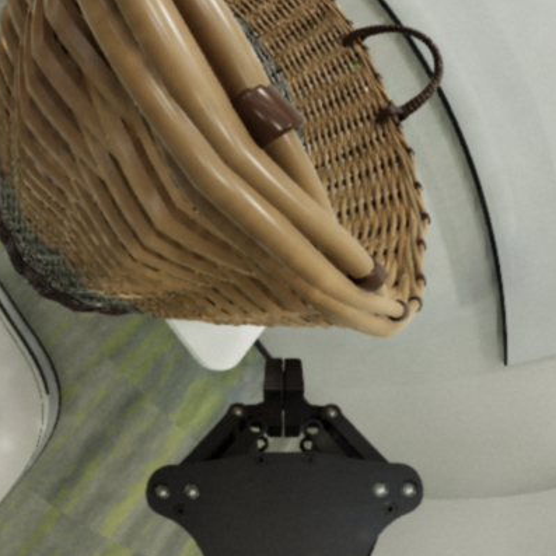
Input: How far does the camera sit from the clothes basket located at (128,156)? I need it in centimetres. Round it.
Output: Close to 4 centimetres.
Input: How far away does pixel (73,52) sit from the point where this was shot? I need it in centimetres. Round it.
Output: 2 centimetres.
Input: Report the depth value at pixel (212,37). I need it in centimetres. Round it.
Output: Roughly 2 centimetres.
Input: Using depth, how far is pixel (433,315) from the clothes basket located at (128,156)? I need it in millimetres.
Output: approx 861 millimetres
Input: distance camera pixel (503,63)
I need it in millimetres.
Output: Roughly 299 millimetres.
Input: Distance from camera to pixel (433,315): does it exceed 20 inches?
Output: yes
